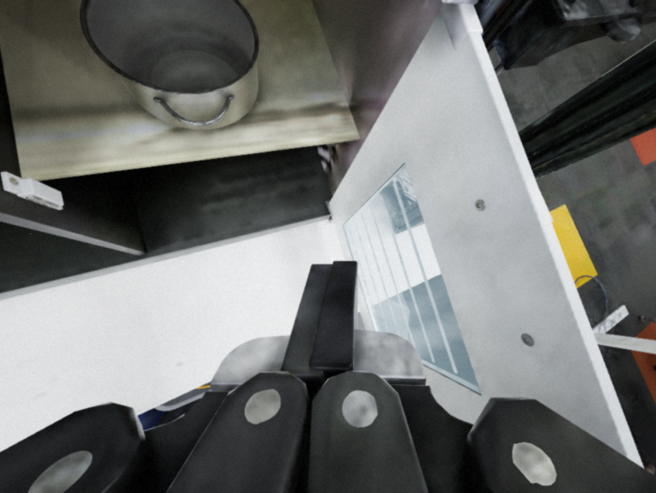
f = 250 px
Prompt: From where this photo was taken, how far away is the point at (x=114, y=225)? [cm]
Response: 32.7 centimeters.

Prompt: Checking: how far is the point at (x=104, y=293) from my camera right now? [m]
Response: 0.443 meters.

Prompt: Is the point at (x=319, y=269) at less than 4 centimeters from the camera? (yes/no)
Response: No.

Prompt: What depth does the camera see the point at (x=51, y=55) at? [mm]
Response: 244 millimeters.

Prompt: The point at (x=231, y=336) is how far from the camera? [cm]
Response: 46.2 centimeters.

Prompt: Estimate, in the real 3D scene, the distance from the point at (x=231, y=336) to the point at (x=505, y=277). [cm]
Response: 45.0 centimeters.

